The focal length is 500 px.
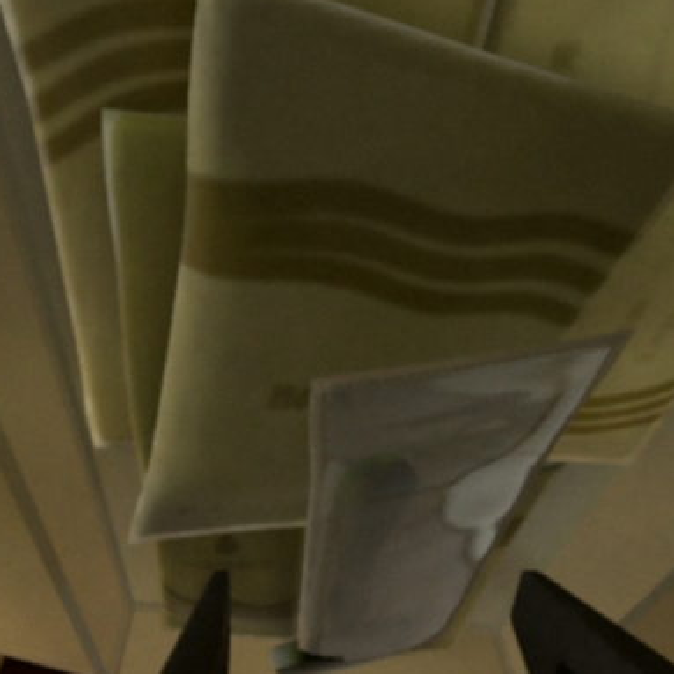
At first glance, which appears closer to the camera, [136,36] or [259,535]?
[136,36]

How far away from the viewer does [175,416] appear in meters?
0.075

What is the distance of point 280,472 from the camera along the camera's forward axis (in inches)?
3.55

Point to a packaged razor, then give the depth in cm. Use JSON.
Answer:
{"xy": [375, 520], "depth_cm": 9.3}

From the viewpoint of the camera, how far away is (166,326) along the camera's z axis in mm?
81

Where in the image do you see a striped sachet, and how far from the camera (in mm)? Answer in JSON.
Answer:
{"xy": [444, 241], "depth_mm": 71}

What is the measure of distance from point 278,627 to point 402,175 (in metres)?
0.154

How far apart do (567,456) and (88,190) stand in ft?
0.412

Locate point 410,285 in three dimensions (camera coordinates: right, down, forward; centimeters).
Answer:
(1.0, -0.7, 7.2)

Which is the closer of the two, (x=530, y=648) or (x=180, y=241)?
(x=180, y=241)

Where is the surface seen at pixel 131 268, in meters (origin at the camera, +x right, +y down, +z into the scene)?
(-0.034, -0.011, 0.076)

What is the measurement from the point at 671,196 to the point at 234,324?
70 mm

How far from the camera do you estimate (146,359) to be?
85 mm

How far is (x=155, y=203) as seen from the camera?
0.073 metres

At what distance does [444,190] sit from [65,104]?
2.26 inches

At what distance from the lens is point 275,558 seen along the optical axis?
131 millimetres

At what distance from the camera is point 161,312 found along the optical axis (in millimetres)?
80

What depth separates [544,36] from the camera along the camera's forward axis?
0.251ft

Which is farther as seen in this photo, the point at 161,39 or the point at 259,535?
the point at 259,535
